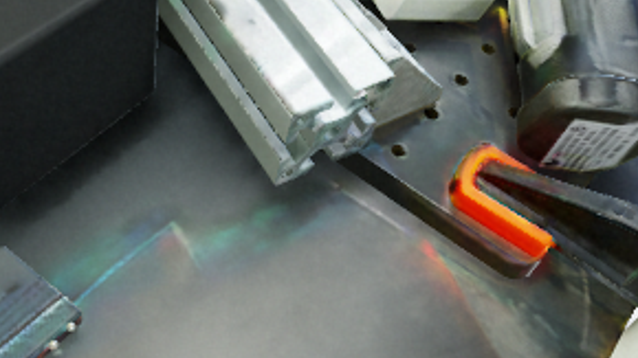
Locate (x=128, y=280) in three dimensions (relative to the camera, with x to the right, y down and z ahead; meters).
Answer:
(-0.062, 0.033, 0.260)

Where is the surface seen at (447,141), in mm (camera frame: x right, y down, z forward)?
(49, -14, 302)

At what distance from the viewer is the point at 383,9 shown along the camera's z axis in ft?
1.045

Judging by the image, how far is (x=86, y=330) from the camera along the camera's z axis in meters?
0.248

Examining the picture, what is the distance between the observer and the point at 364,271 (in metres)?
0.277

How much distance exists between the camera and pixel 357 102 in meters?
0.261

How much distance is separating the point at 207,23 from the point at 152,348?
0.356 feet

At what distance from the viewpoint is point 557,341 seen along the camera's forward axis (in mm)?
273

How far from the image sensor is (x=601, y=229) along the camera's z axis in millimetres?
262

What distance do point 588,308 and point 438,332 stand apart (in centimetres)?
5.7

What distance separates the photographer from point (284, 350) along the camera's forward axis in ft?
0.837

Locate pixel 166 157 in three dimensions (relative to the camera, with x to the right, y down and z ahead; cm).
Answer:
(-5.6, -0.8, 29.2)

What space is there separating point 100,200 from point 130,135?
0.031 m

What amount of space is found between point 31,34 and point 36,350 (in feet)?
0.299

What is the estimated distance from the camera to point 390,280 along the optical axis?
277 millimetres

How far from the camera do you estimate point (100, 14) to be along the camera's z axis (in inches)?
9.49
